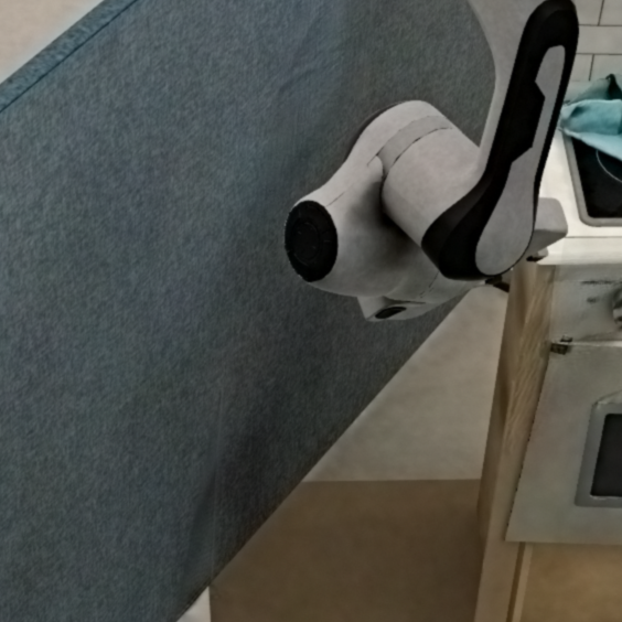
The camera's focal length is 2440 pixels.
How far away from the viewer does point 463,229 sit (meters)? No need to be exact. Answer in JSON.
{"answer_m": 2.0}
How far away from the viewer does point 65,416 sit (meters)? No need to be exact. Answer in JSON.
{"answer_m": 2.4}
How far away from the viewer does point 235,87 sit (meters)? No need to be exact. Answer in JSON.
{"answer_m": 2.4}
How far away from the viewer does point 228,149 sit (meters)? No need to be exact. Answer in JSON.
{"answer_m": 2.5}
